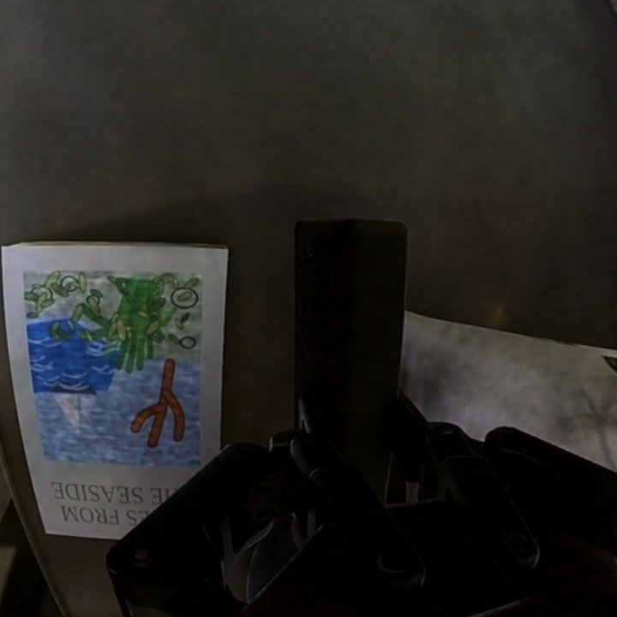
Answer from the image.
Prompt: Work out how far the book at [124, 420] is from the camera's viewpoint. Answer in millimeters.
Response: Depth: 225 mm.

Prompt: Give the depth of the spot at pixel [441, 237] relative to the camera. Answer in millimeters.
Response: Roughly 282 mm from the viewpoint.

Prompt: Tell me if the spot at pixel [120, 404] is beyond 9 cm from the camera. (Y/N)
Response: Y

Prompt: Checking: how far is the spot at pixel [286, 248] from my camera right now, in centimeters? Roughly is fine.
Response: Maybe 25 cm.

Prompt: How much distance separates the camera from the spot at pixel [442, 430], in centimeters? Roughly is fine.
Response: Approximately 12 cm.

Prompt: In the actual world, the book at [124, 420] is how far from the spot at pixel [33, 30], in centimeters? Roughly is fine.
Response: roughly 25 cm

